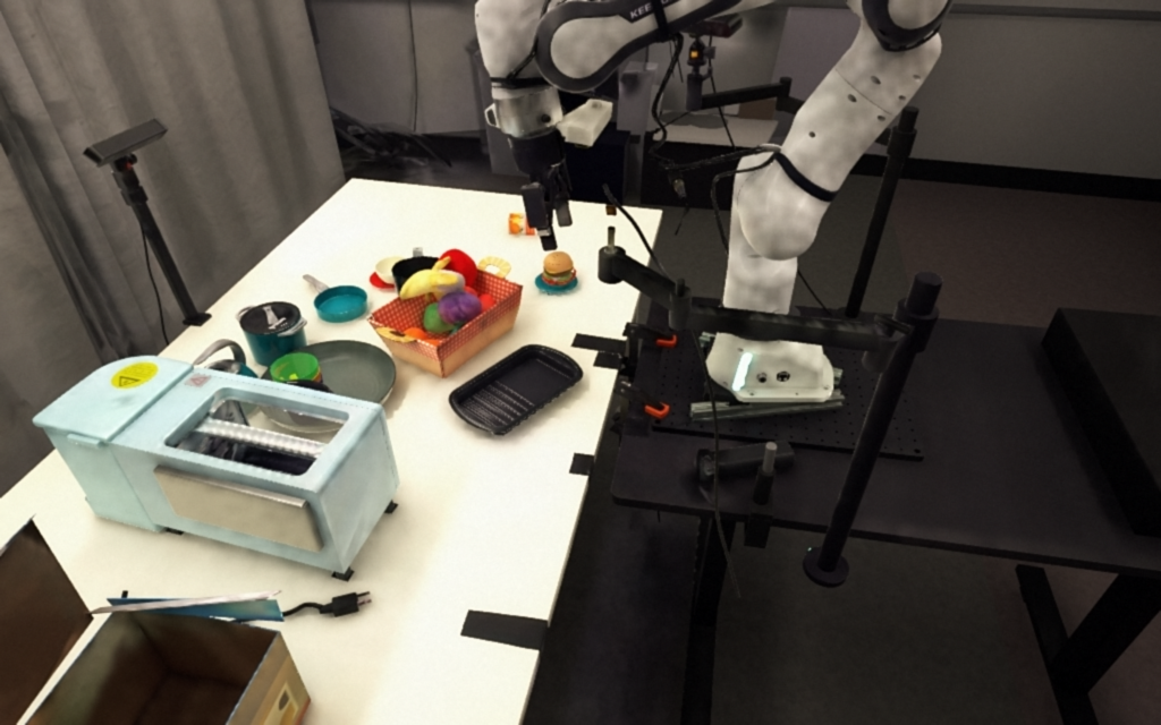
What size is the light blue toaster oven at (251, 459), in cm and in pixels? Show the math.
Real size ≈ 49.7 cm
Edges: (47, 406), (393, 497)
Size in the image = sqrt((393 - 47)^2 + (497 - 406)^2) = 358 px
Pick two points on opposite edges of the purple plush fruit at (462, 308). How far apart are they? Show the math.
Real size ≈ 8.7 cm
Edges: (437, 308), (481, 308)
Size in the image = 481 - 437 = 44 px
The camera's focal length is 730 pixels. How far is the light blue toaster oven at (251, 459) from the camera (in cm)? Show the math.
Distance from the camera = focal length * real size / size in the image = 730 * 49.7 / 358 = 101.3 cm
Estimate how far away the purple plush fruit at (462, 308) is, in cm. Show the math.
Distance from the camera = focal length * real size / size in the image = 730 * 8.7 / 44 = 144.3 cm
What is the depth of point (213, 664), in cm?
90.6
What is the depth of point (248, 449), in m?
1.198
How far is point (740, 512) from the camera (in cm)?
113.4
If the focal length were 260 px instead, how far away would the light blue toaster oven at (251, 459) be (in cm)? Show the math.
Distance from the camera = focal length * real size / size in the image = 260 * 49.7 / 358 = 36.1 cm
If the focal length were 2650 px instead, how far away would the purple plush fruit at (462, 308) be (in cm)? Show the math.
Distance from the camera = focal length * real size / size in the image = 2650 * 8.7 / 44 = 524.0 cm
